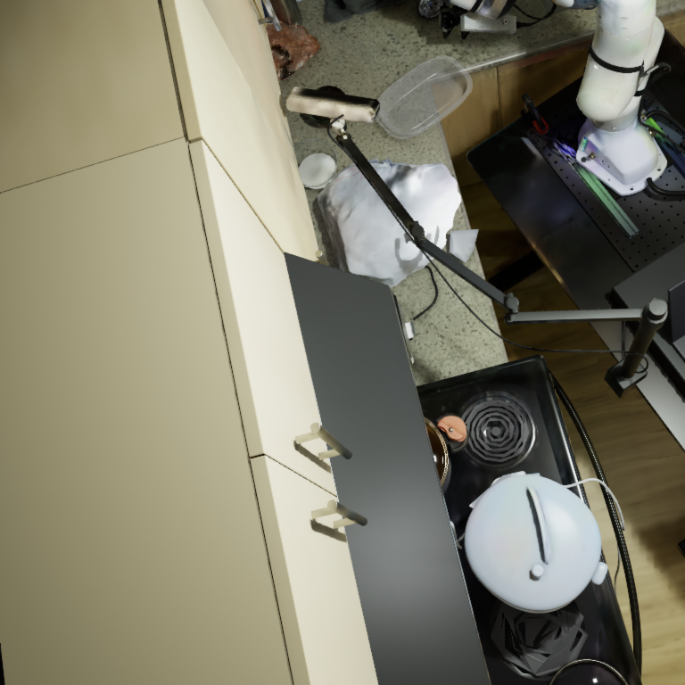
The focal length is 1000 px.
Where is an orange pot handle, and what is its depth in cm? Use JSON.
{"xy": [449, 424], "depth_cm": 213.9}
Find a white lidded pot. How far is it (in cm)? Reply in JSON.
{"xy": [540, 553], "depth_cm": 192.9}
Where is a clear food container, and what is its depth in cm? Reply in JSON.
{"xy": [420, 86], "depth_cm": 258.7}
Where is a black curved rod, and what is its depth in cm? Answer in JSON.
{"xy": [636, 643], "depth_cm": 217.3}
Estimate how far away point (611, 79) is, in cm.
202.5
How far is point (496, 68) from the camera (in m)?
2.656
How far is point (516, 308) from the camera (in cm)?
183.7
